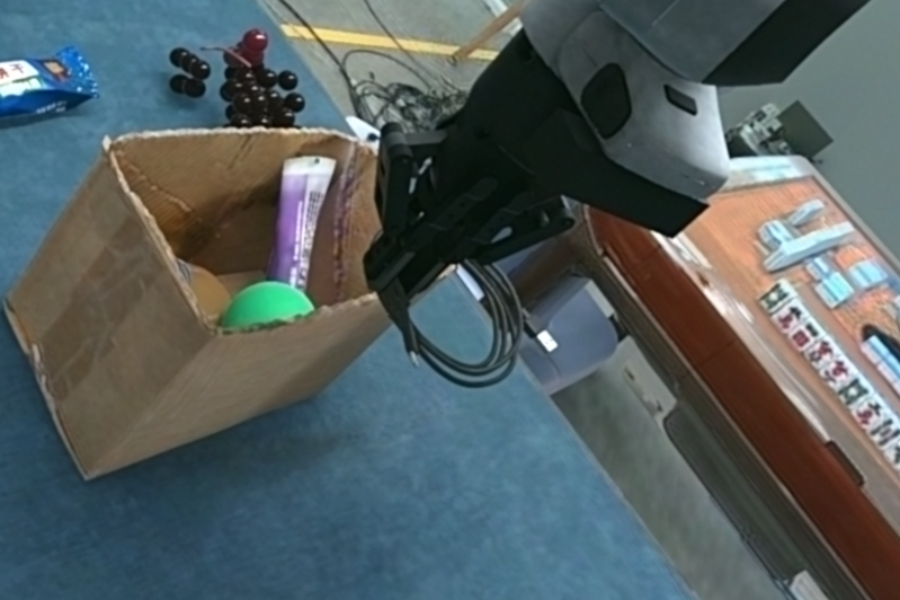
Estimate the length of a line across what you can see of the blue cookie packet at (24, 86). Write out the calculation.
Actual size ≈ 4.4 cm
Edges: (20, 58), (29, 114)
Size in the image = √((29 - 20)² + (114 - 58)²) = 57 px
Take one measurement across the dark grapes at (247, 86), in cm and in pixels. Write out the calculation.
Actual size ≈ 7.1 cm
Edges: (219, 94), (294, 74)
Size in the image = √((294 - 219)² + (94 - 74)²) = 78 px
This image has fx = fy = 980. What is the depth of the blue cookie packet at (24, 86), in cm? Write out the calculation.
Distance from the camera = focal length × actual size / size in the image = 980 × 4.4 / 57 = 75.6 cm
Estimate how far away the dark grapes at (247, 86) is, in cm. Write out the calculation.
Distance from the camera = focal length × actual size / size in the image = 980 × 7.1 / 78 = 89.2 cm
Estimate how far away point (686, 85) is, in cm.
43.9
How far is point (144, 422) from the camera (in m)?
0.562
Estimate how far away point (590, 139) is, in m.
0.419
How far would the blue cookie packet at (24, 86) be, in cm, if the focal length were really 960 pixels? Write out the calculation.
Distance from the camera = focal length × actual size / size in the image = 960 × 4.4 / 57 = 74.1 cm
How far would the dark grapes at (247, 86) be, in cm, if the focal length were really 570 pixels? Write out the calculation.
Distance from the camera = focal length × actual size / size in the image = 570 × 7.1 / 78 = 51.9 cm
